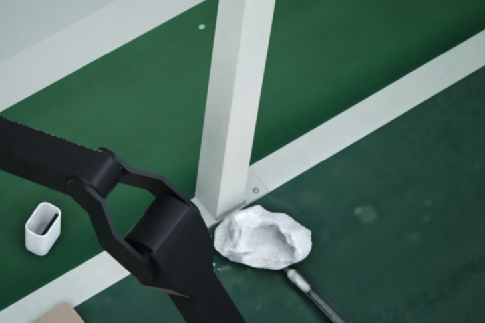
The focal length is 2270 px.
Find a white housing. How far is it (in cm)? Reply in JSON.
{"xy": [40, 228], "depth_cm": 252.0}
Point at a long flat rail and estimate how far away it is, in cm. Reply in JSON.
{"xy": [484, 53], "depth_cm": 268.0}
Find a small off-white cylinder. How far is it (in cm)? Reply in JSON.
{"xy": [305, 287], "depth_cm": 247.5}
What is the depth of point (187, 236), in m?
2.135
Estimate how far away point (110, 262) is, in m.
2.502
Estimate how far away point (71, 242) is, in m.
2.515
